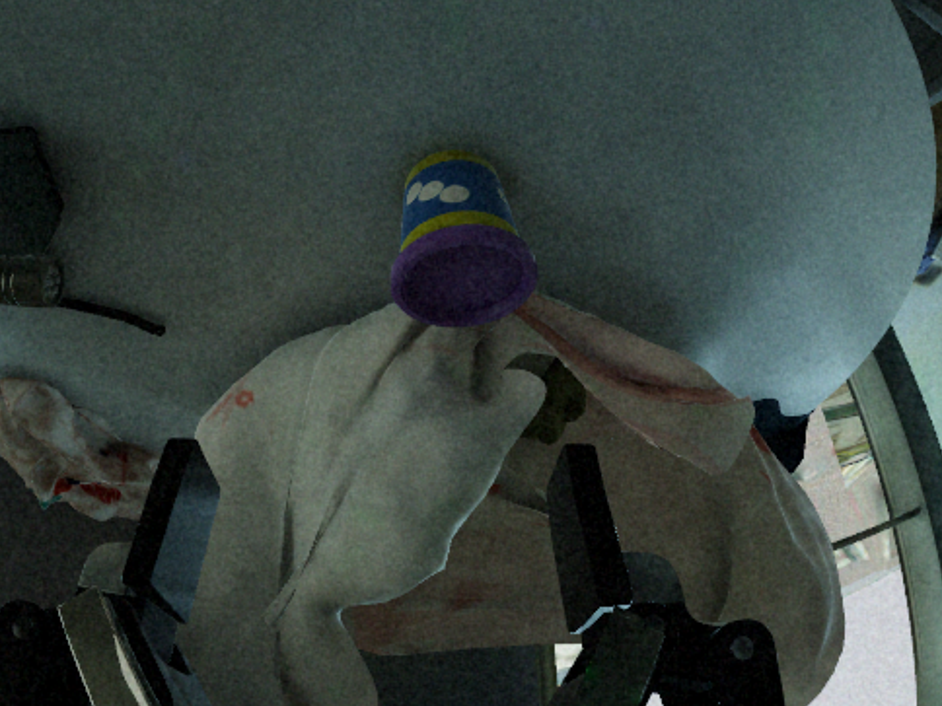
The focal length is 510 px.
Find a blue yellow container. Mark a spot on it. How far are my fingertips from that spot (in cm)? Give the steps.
Where the fingertips would meet: at (378, 431), depth ≈ 11.9 cm
Blue yellow container: at (477, 199), depth ≈ 16.8 cm
Forward = object depth - fingertip depth = 16.8 - 11.9 = 4.9 cm
Right of the fingertips ≈ 3.0 cm
Down from the fingertips ≈ -7.0 cm
Distance = √(forward² + right² + down²) = √(4.9² + 3.0² + (-7.0)²) = 9.1 cm
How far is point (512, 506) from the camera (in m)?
0.269
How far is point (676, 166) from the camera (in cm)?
19.0
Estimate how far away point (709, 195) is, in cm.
20.4
